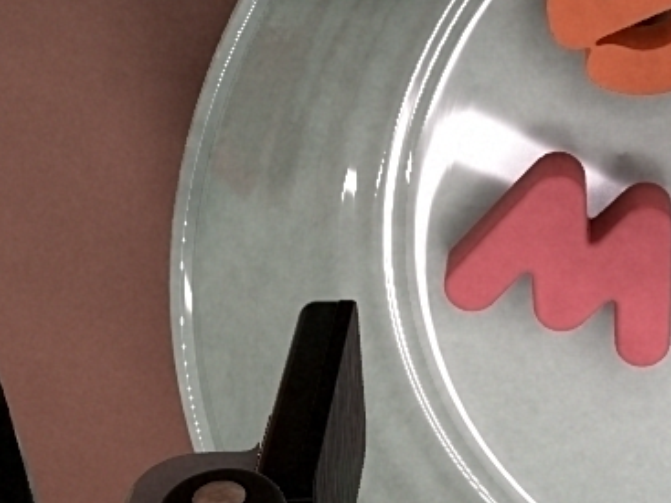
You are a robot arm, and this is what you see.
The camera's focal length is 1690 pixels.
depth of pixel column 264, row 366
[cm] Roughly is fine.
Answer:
24
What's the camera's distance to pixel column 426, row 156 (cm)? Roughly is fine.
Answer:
24
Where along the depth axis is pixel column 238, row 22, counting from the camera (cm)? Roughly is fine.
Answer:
20
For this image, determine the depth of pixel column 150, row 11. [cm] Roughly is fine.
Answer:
25
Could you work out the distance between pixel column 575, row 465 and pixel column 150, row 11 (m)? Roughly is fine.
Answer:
0.09
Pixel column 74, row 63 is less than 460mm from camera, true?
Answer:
yes
